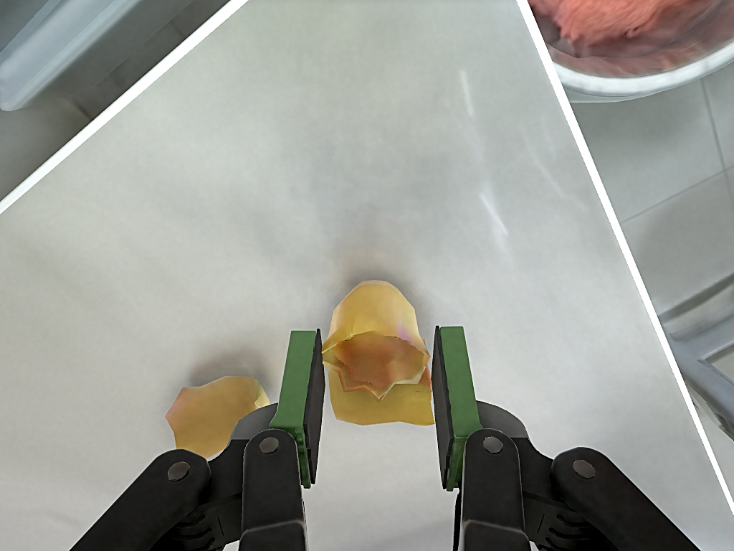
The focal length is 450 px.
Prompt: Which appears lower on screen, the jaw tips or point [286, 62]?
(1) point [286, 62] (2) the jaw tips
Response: 2

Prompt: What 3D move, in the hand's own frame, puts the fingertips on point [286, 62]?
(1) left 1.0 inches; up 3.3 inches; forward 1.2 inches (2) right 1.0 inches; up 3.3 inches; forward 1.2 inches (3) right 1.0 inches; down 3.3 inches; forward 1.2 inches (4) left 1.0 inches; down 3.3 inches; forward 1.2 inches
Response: 1

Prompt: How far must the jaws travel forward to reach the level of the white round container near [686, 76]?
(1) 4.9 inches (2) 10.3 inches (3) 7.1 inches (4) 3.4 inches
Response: 2

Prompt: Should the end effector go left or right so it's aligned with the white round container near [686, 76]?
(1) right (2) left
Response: 1

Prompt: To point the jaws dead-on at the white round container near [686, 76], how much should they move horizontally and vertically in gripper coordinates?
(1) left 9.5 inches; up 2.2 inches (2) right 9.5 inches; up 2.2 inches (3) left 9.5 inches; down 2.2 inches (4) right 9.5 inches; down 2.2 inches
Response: 2

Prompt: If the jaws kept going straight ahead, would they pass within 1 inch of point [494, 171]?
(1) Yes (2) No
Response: 2

